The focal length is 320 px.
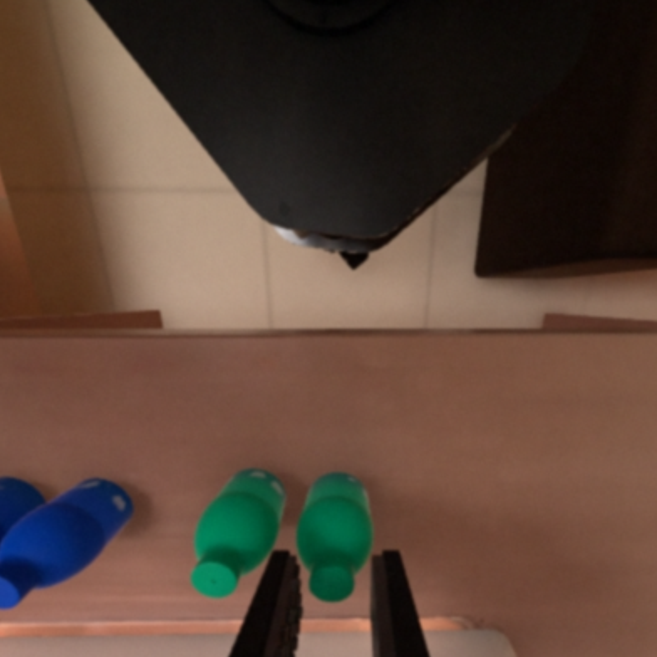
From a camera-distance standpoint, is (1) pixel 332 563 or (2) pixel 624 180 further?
(2) pixel 624 180

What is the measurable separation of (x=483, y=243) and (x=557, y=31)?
389mm

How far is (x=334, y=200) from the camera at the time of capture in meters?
0.434

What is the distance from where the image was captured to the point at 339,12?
415 millimetres

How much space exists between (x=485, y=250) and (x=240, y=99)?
54.4 centimetres

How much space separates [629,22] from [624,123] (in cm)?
10.1

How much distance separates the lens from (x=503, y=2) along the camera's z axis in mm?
411

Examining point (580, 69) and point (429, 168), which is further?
point (580, 69)

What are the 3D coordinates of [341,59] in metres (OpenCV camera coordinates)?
(0.025, -0.258, 0.428)

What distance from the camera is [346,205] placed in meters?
0.433

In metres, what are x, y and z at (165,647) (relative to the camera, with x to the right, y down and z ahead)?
(-0.072, 0.146, 0.115)

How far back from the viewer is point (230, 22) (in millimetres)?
437

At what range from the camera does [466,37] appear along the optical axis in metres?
0.415

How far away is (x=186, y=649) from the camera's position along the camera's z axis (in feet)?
0.370

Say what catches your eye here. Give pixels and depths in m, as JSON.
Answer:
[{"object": "small green container", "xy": [344, 508], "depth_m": 0.086}, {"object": "small blue cylinder", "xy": [74, 530], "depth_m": 0.094}]

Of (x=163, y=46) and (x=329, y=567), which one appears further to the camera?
(x=163, y=46)

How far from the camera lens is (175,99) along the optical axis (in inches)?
17.57

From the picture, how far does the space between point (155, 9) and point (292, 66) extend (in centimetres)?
14.5
